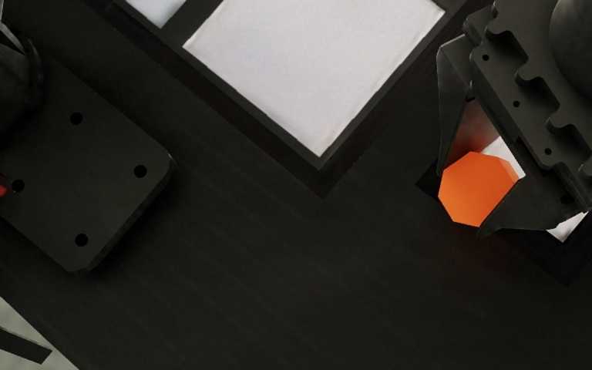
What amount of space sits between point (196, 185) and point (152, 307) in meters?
0.060

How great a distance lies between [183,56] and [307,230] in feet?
0.341

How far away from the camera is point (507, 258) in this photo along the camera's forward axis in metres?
0.573

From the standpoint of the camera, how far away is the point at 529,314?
1.856 ft

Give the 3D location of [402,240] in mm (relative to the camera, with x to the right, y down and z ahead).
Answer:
(48, 25, 581)

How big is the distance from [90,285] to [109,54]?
0.366ft

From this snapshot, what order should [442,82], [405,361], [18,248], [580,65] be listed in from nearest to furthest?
[580,65] → [442,82] → [405,361] → [18,248]

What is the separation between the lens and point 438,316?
571mm

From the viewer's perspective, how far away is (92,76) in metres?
0.620

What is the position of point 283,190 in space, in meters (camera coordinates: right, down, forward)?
(-0.006, 0.003, 0.594)

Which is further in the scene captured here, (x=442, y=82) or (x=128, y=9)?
(x=128, y=9)

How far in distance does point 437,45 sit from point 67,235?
18.9cm

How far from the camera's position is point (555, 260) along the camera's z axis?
570 millimetres

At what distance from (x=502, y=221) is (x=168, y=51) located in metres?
0.199

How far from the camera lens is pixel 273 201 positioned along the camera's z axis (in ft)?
1.947

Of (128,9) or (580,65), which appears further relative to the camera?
(128,9)

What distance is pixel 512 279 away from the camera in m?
0.570

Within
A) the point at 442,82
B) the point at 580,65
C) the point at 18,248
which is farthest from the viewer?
the point at 18,248

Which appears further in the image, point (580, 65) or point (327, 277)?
point (327, 277)

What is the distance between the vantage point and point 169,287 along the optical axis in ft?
1.935

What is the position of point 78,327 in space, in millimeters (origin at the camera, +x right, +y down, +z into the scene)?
(-99, 65, 591)

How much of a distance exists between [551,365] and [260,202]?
5.82 inches

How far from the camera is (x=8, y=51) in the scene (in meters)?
0.573
